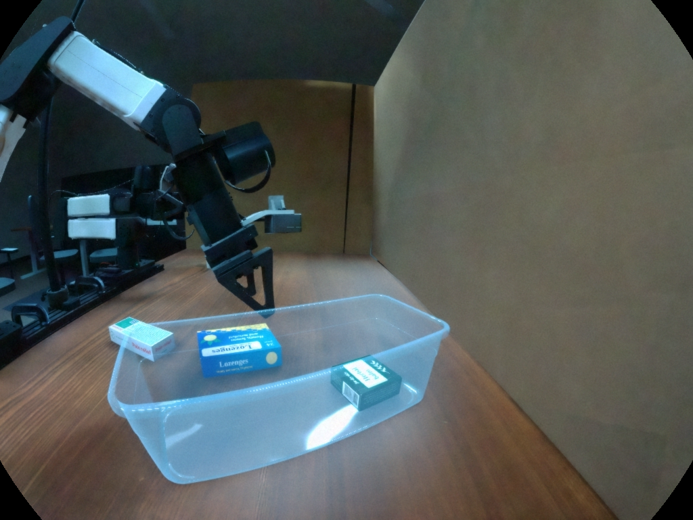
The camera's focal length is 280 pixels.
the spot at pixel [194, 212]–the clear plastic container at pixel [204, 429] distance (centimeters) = 23
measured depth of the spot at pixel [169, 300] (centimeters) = 52
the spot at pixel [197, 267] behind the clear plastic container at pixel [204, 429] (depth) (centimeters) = 67
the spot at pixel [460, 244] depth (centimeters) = 44
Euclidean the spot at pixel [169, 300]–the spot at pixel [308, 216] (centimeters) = 71
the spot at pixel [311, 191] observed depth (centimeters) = 111
